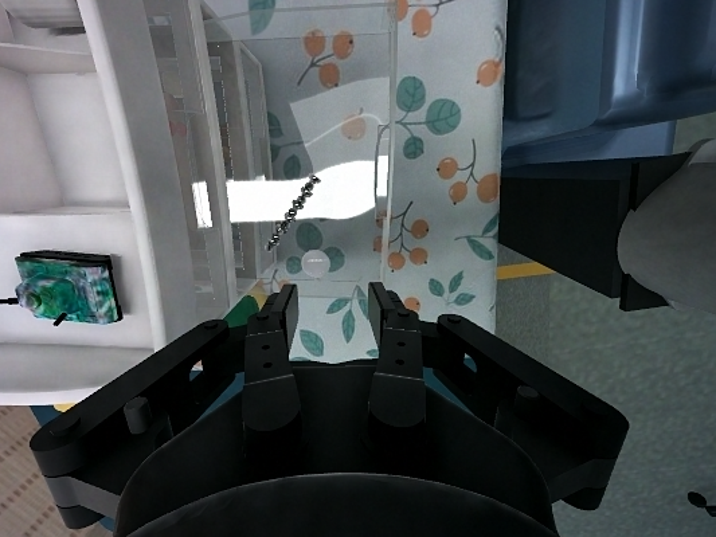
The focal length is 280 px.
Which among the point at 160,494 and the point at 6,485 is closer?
the point at 160,494

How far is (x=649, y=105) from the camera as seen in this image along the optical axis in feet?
1.13

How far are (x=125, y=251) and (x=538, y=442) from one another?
7.40 inches

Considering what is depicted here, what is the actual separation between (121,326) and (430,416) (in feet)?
0.58

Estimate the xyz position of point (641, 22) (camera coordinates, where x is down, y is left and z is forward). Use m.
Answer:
(-0.253, -0.286, 0.315)

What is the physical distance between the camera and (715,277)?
27.0 centimetres

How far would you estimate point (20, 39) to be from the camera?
0.363 ft

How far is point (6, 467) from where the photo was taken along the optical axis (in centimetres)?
47.6

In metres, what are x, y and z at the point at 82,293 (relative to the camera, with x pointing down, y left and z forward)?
(0.013, 0.140, 0.132)

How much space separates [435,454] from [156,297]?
133mm

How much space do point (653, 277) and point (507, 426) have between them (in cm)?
37.0

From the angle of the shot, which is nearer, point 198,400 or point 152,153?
point 198,400

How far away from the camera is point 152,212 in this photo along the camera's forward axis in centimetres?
12.0

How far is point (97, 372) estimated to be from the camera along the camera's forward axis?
0.14 metres

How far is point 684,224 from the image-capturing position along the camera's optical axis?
28.8cm

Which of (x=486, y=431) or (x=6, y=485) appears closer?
(x=486, y=431)

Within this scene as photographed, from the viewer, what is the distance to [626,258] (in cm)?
33.9
